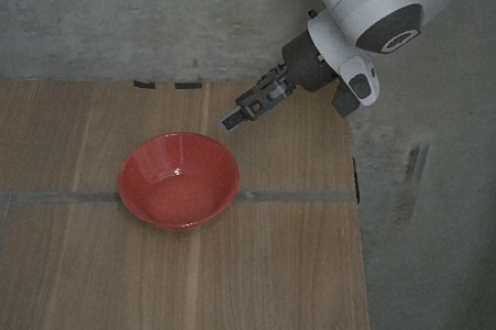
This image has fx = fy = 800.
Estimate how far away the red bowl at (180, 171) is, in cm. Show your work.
True span ≈ 16.0 cm
Edge pixels: (117, 181), (239, 181)
Span in pixels = 239 - 117 = 122 px
Distance from the camera = focal length × true span / span in pixels = 800 × 16.0 / 122 = 104.9 cm
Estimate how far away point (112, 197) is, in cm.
109.9
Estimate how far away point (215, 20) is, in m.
1.175
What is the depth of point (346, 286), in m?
1.017
